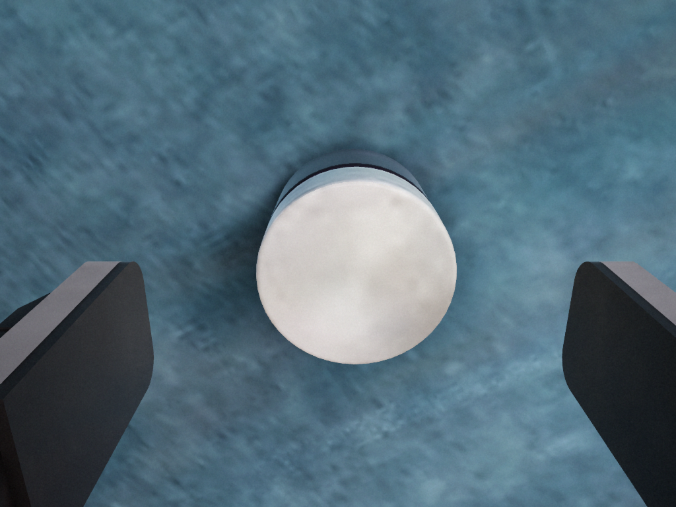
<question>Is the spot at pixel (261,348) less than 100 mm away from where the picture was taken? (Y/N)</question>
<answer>N.</answer>
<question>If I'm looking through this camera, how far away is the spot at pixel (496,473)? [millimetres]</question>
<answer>Roughly 173 mm.</answer>
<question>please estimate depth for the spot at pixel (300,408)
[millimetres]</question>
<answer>Roughly 165 mm.</answer>
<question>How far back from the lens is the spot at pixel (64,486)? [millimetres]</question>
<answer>Roughly 63 mm.</answer>
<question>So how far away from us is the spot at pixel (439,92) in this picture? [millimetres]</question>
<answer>Roughly 132 mm.</answer>
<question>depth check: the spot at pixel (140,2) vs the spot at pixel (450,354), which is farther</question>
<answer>The spot at pixel (450,354).</answer>
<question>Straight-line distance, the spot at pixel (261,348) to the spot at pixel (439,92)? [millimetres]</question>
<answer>Roughly 83 mm.</answer>
